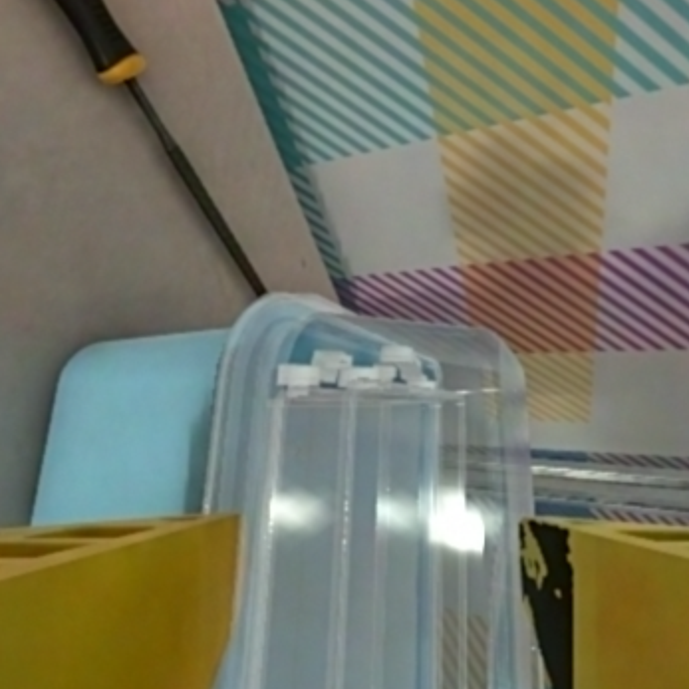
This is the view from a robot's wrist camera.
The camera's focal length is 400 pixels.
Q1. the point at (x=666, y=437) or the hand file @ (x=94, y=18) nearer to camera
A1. Of the two, the point at (x=666, y=437) and the hand file @ (x=94, y=18), the one nearest the camera is the hand file @ (x=94, y=18).

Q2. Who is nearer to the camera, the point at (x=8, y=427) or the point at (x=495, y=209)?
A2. In the depth comparison of the point at (x=8, y=427) and the point at (x=495, y=209), the closer one is the point at (x=8, y=427).

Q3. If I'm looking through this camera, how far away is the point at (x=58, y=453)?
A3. The depth at the point at (x=58, y=453) is 115 mm.

